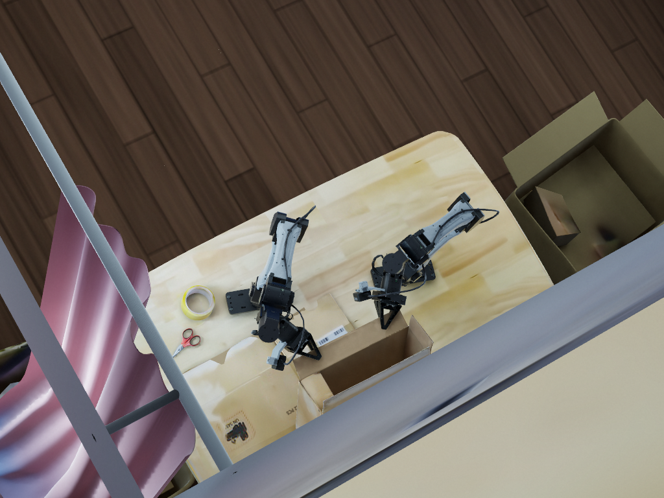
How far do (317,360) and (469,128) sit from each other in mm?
1852

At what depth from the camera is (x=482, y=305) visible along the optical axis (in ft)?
14.860

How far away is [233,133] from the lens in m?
5.360

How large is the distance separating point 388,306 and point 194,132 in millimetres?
1549

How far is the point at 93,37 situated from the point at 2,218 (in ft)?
2.570

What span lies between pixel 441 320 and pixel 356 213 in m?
0.427

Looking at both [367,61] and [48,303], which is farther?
[367,61]

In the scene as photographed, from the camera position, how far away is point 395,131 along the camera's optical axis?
5.504 meters

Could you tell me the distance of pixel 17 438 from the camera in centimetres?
374.5

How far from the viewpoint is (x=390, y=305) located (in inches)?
160.04

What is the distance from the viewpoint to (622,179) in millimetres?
5290

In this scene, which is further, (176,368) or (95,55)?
(95,55)

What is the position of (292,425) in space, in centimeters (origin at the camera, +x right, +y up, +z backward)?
(-11.5, -51.8, -426.0)

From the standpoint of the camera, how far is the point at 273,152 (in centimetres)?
536.9

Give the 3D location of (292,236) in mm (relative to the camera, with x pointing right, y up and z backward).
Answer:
(-108, 35, -3980)

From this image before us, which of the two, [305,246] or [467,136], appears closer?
[305,246]

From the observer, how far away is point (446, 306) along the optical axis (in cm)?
450.3
